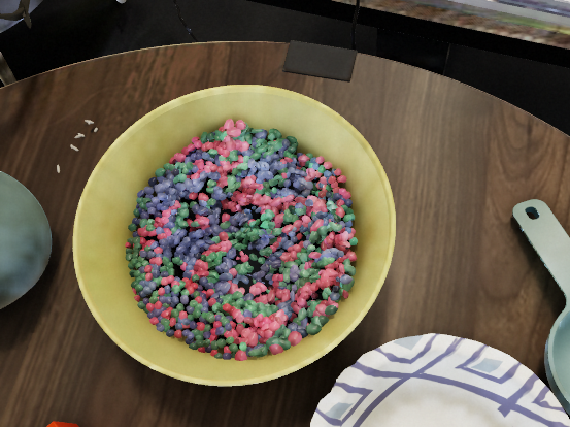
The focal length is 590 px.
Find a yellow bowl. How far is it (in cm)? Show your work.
Position in the image: (138, 153)
Edges: (73, 235), (395, 235)
Size in the image = 395 − 73 = 322 px
Physical size ≈ 17.8 cm
Distance = focal length × physical size / size in the image = 590 × 17.8 / 322 = 32.6 cm
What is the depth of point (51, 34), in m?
1.80
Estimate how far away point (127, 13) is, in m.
1.81
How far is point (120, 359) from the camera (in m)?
0.37
